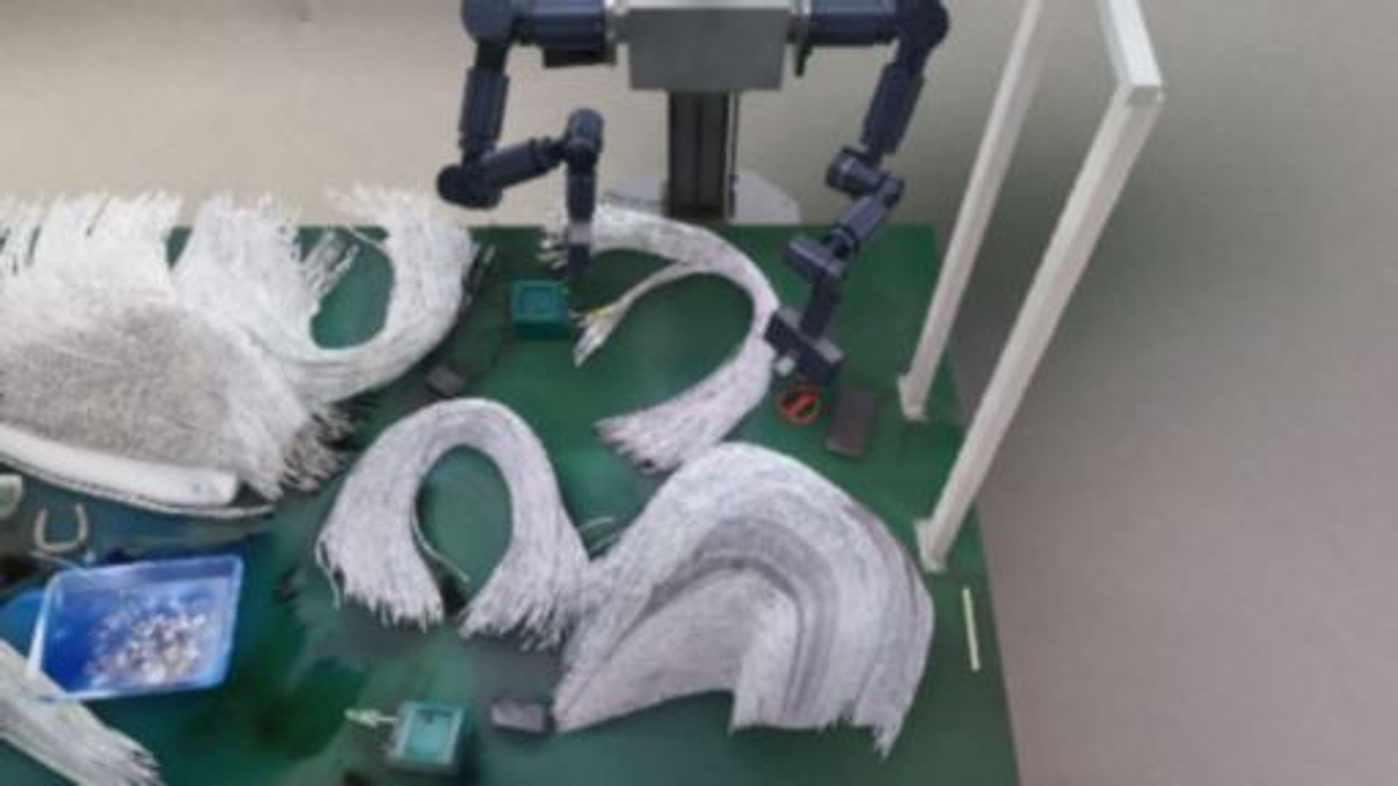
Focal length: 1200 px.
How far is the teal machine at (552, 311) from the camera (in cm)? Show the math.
Actual size ≈ 19.6 cm
Edge pixels: (513, 311), (610, 311)
Size in pixels = 610 − 513 = 97 px
Depth = focal length × actual size / size in pixels = 1200 × 19.6 / 97 = 242.5 cm
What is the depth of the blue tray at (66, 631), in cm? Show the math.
Actual size ≈ 33.9 cm
Edge pixels: (32, 639), (234, 620)
Size in pixels = √((234 − 32)² + (639 − 620)²) = 203 px
Depth = focal length × actual size / size in pixels = 1200 × 33.9 / 203 = 200.4 cm
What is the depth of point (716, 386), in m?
2.390
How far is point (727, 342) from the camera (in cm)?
245.3
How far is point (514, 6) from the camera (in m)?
2.237
